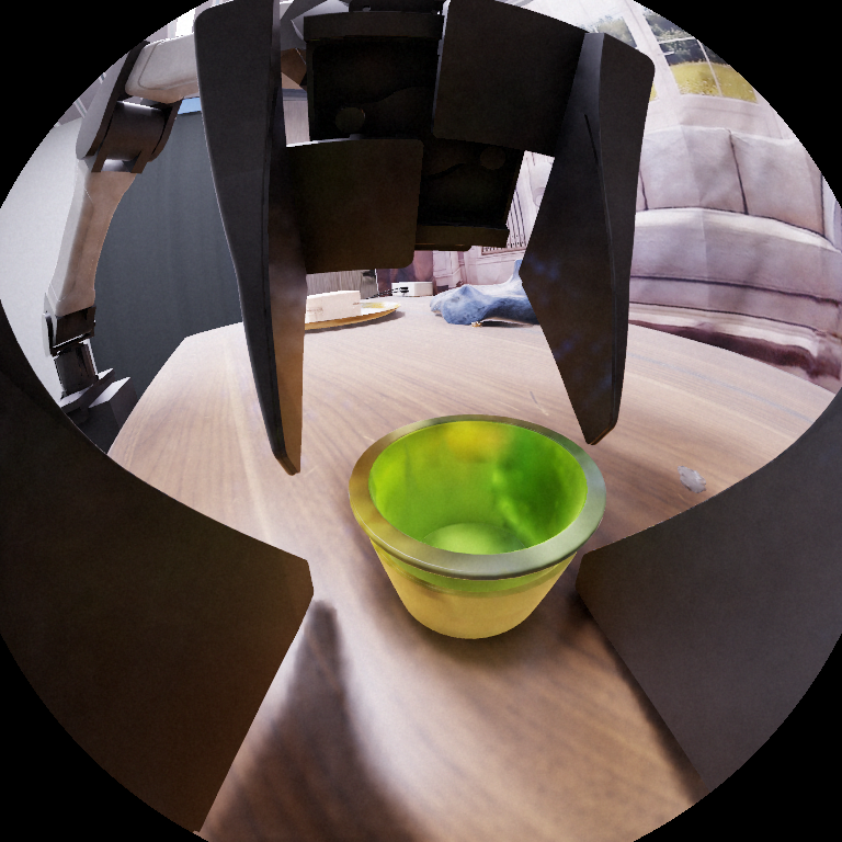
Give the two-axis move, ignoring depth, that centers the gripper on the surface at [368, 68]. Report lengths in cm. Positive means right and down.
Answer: (-2.4, -15.3)
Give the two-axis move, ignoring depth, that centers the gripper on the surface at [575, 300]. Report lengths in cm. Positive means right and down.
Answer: (3.6, -7.3)
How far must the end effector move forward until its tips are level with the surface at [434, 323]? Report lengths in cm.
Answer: 41.8
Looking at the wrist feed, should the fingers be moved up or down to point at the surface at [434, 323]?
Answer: up
